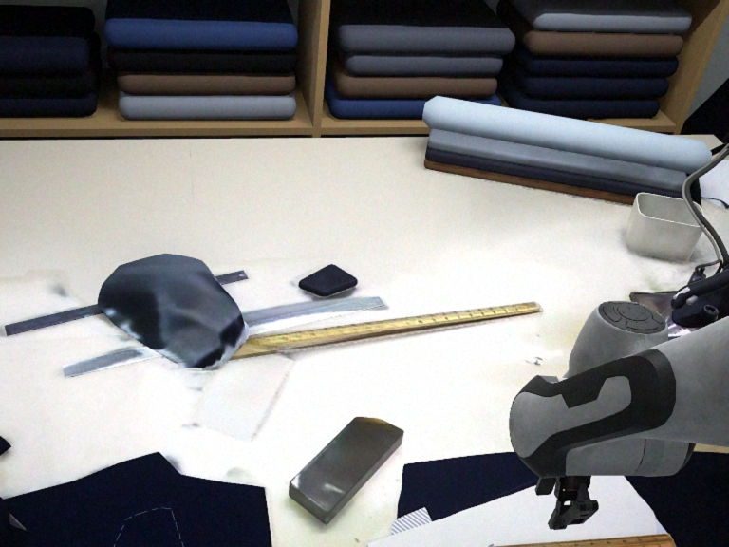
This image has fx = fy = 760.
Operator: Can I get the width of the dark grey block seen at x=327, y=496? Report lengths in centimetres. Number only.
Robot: 8
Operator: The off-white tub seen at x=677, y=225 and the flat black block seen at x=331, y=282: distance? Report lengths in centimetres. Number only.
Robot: 76
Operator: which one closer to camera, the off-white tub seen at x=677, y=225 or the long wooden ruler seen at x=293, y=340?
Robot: long wooden ruler
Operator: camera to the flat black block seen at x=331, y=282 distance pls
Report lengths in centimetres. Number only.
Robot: 149
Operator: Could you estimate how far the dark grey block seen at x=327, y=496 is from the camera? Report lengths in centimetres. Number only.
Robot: 109
